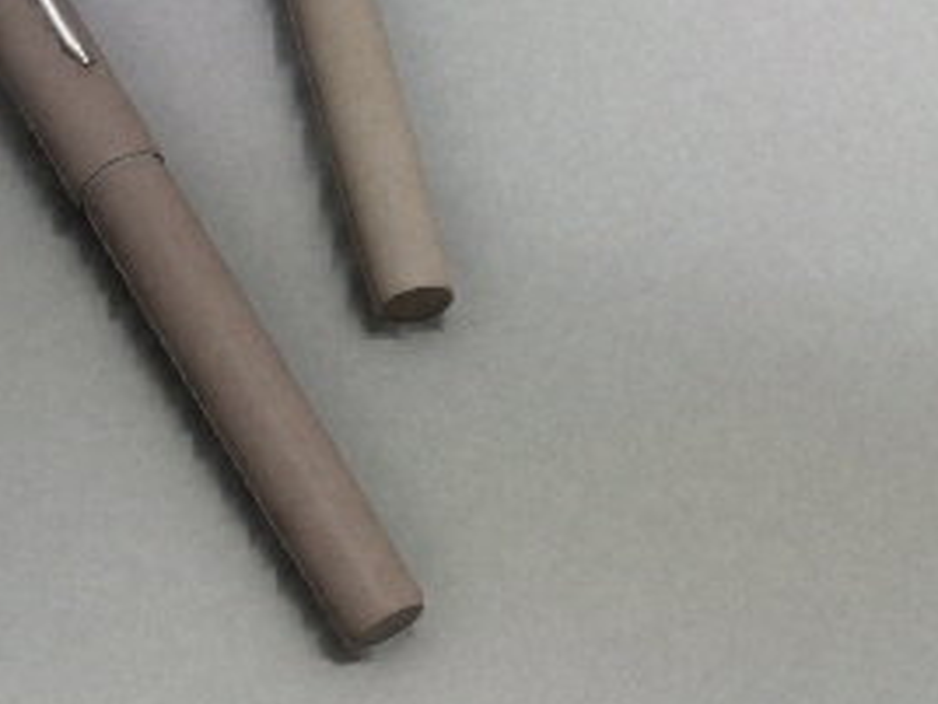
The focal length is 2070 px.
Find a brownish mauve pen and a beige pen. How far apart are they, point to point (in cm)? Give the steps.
Brownish mauve pen: at (152, 253), depth ≈ 28.7 cm
Beige pen: at (390, 257), depth ≈ 29.6 cm
Gap across the image ≈ 3.2 cm
Depth gap = 29.6 - 28.7 = 0.9 cm
Distance = √(gap across the image² + depth gap²) = √(3.2² + 0.9²) = 3.3 cm
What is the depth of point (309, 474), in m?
0.279
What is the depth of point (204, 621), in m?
0.282
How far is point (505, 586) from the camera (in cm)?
29.3
